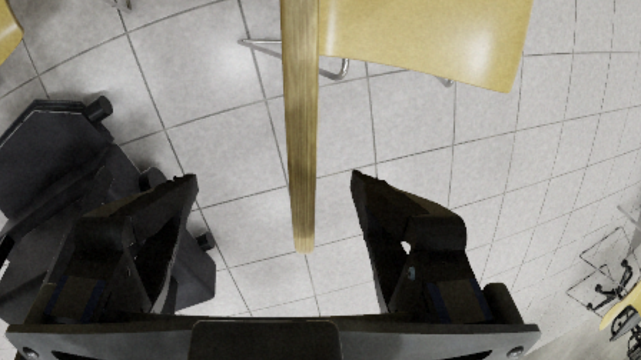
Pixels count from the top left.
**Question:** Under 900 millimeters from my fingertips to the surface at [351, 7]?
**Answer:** Yes.

